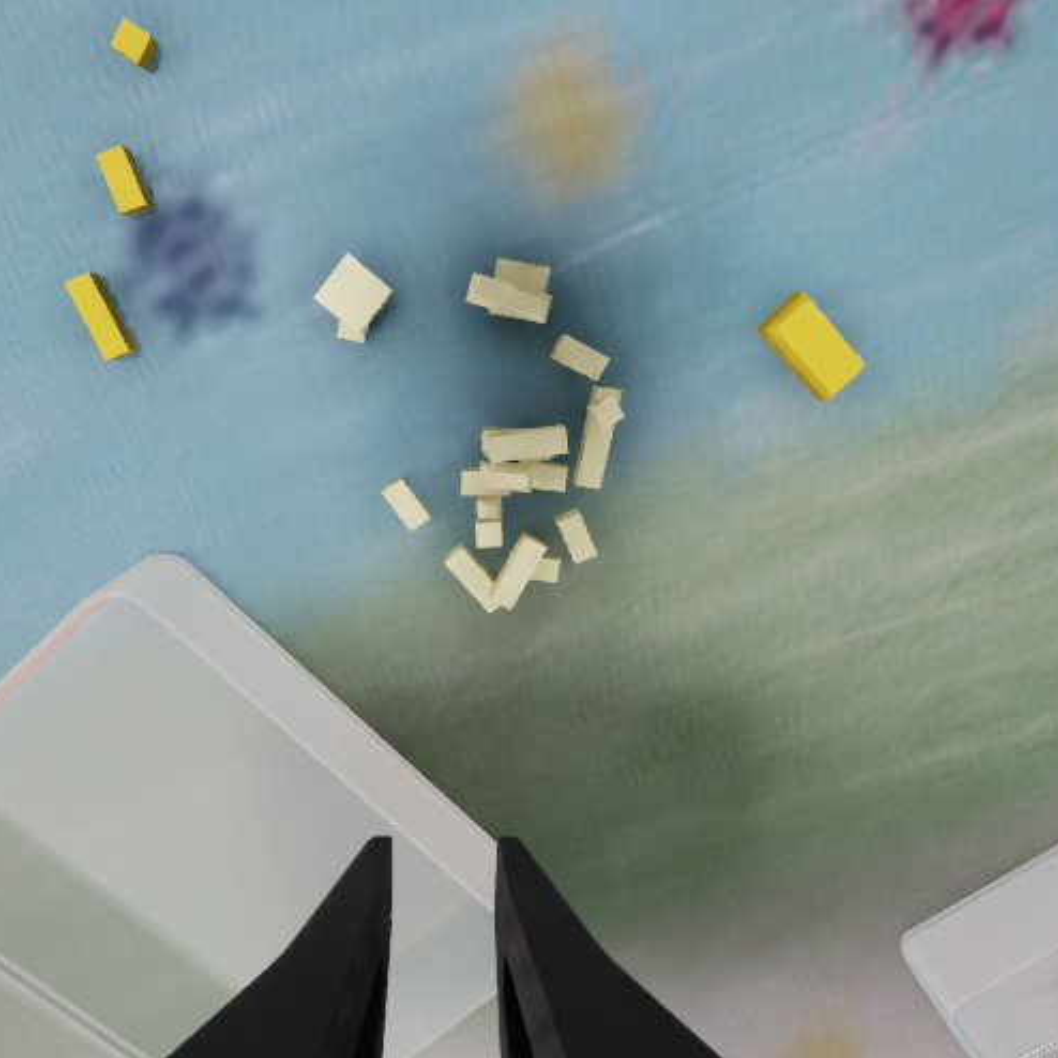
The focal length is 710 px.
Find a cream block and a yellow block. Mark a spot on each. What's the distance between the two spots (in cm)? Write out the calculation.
Cream block: pixel (508, 442), depth ≈ 10.9 cm
Yellow block: pixel (797, 345), depth ≈ 11.1 cm
Difference in the image plane ≈ 4.8 cm
Depth difference = 11.1 - 10.9 = 0.2 cm
Straight-line distance = √(difference in the image plane² + depth difference²) = √(4.8² + 0.2²) = 4.8 cm
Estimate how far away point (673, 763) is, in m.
0.135
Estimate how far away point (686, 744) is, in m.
0.134
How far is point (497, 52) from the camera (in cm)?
10.2
